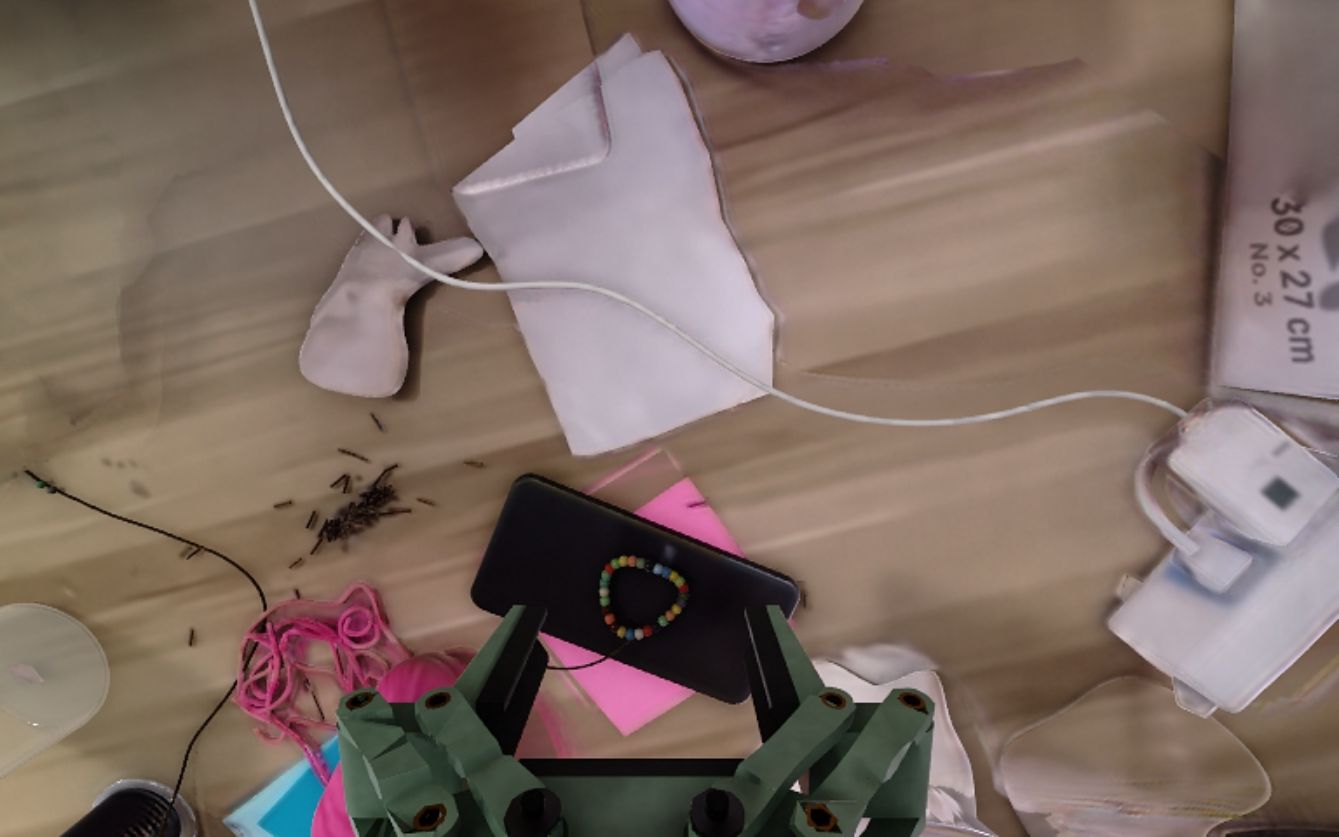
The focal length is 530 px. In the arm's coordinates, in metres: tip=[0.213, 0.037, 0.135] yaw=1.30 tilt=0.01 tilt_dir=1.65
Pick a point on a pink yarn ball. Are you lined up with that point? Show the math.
Pink yarn ball: pixel (414, 684)
Going straight down, the gripper lands at: (652, 539)
Error right in the picture ≈ -0.118 m
Error up in the picture ≈ -0.065 m
Picture right, in the arm's axes = (cos(yaw), sin(yaw)) = (cos(1.30), sin(1.30)) = (0.267, 0.964)
Picture up, in the arm's axes = (-sin(yaw), cos(yaw)) = (-0.964, 0.267)
Move = error right · picture right + error up · picture up = -0.118 · (0.267, 0.964) + (-0.065) · (-0.964, 0.267) = (0.031, -0.131) m
Goal = tip + move = (0.213, 0.037) + (0.031, -0.131) = (0.244, -0.094) m
Distance to move = √(0.031² + (-0.131)²) = 0.135 m
Lined up (within 0.02 m)? 0.135 ≥ 0.02, so no
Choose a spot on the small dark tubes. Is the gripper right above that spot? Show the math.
Small dark tubes: pixel (361, 508)
Going straight down, the gripper lands at: (652, 539)
Error right in the picture ≈ -0.154 m
Error up in the picture ≈ 0.015 m
Picture right, in the arm's axes = (cos(yaw), sin(yaw)) = (cos(1.30), sin(1.30)) = (0.267, 0.964)
Picture up, in the arm's axes = (-sin(yaw), cos(yaw)) = (-0.964, 0.267)
Move = error right · picture right + error up · picture up = -0.154 · (0.267, 0.964) + 0.015 · (-0.964, 0.267) = (-0.056, -0.144) m
Goal = tip + move = (0.213, 0.037) + (-0.056, -0.144) = (0.157, -0.107) m
Distance to move = √((-0.056)² + (-0.144)²) = 0.155 m
Lined up (within 0.02 m)? 0.155 ≥ 0.02, so no
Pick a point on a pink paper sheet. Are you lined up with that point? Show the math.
Pink paper sheet: pixel (628, 691)
Going straight down, the gripper lands at: (652, 539)
Error right in the picture ≈ -0.014 m
Error up in the picture ≈ -0.093 m
Picture right, in the arm's axes = (cos(yaw), sin(yaw)) = (cos(1.30), sin(1.30)) = (0.267, 0.964)
Picture up, in the arm's axes = (-sin(yaw), cos(yaw)) = (-0.964, 0.267)
Move = error right · picture right + error up · picture up = -0.014 · (0.267, 0.964) + (-0.093) · (-0.964, 0.267) = (0.086, -0.038) m
Goal = tip + move = (0.213, 0.037) + (0.086, -0.038) = (0.299, -0.001) m
Distance to move = √(0.086² + (-0.038)²) = 0.094 m
Lined up (within 0.02 m)? 0.094 ≥ 0.02, so no
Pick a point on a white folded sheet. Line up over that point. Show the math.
White folded sheet: pixel (619, 131)
Going straight down, the gripper lands at: (652, 539)
Error right in the picture ≈ -0.015 m
Error up in the picture ≈ 0.202 m
Picture right, in the arm's axes = (cos(yaw), sin(yaw)) = (cos(1.30), sin(1.30)) = (0.267, 0.964)
Picture up, in the arm's axes = (-sin(yaw), cos(yaw)) = (-0.964, 0.267)
Move = error right · picture right + error up · picture up = -0.015 · (0.267, 0.964) + 0.202 · (-0.964, 0.267) = (-0.199, 0.039) m
Goal = tip + move = (0.213, 0.037) + (-0.199, 0.039) = (0.014, 0.076) m
Distance to move = √((-0.199)² + 0.039²) = 0.203 m
Lined up to begin with (within 0.02 m)? 0.203 ≥ 0.02, so no
